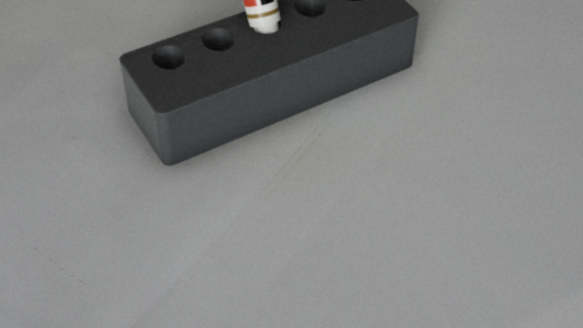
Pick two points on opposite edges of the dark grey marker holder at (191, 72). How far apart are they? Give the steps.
Actual span ~ 15.1 cm
Edges: (131, 115), (415, 9)
Span in pixels = sqrt((415 - 131)**2 + (115 - 9)**2) = 303 px
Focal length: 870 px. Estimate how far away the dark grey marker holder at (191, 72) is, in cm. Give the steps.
Depth = focal length * actual span / span in pixels = 870 * 15.1 / 303 = 43.4 cm
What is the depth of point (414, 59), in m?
0.47
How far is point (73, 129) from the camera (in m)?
0.43
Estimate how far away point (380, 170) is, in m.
0.41
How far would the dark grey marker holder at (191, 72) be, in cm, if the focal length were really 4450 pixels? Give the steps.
Depth = focal length * actual span / span in pixels = 4450 * 15.1 / 303 = 221.8 cm
